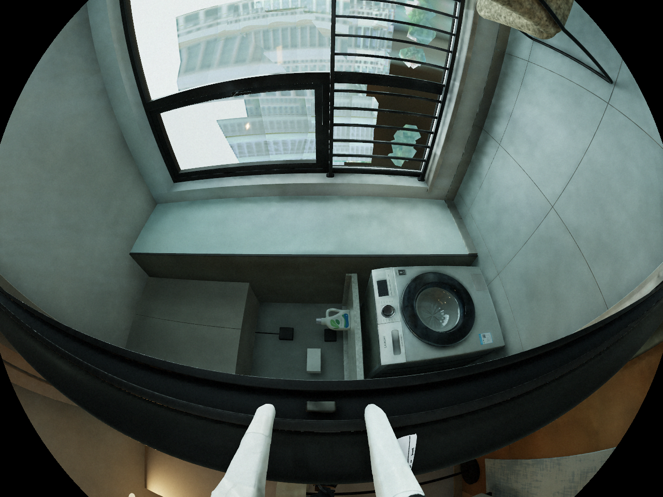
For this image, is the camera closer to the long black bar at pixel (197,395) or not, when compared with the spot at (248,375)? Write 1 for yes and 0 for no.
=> 1
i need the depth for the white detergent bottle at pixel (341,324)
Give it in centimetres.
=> 168.3 centimetres.
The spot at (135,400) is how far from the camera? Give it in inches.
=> 4.9 inches.
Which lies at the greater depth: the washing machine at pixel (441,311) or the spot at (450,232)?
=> The spot at (450,232).
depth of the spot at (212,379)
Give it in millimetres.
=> 142 millimetres.
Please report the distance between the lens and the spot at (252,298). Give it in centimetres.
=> 186.9 centimetres.
